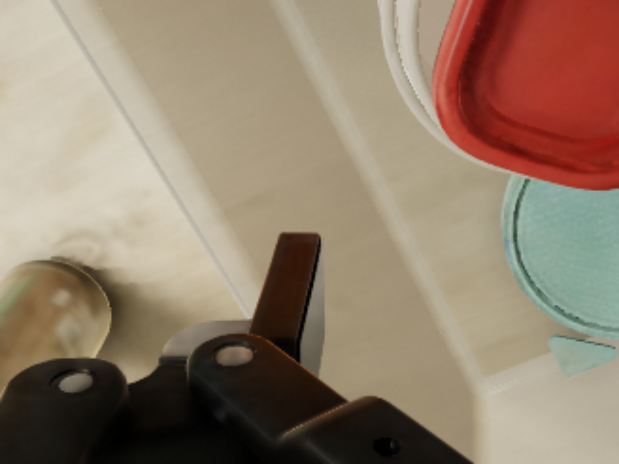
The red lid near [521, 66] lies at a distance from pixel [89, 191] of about 19.2cm.
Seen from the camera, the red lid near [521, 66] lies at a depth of 22.5cm.
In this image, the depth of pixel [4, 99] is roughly 34.0cm.
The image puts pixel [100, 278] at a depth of 37.2cm.
